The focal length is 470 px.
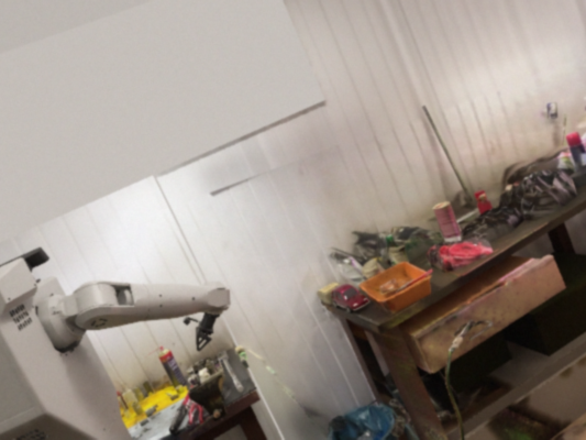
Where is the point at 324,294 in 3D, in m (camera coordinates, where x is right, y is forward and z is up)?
(0.155, 2.290, -0.361)

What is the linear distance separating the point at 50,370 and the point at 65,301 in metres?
0.185

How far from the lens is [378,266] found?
87.49 inches

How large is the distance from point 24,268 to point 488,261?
174.8 centimetres

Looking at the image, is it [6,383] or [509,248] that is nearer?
[6,383]

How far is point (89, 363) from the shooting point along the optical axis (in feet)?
4.656

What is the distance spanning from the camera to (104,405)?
4.590 ft

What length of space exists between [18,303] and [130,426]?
97.2 centimetres

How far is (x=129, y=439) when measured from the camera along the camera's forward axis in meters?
1.451

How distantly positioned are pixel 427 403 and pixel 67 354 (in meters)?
1.419

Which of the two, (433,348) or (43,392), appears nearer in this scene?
(43,392)

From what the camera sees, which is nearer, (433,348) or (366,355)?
(433,348)

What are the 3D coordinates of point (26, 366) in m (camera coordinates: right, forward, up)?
(-0.642, 1.121, -0.355)

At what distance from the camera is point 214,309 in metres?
1.601

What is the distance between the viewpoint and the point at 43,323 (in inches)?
49.74

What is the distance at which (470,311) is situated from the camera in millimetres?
1963

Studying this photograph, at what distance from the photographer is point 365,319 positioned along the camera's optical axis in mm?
1979
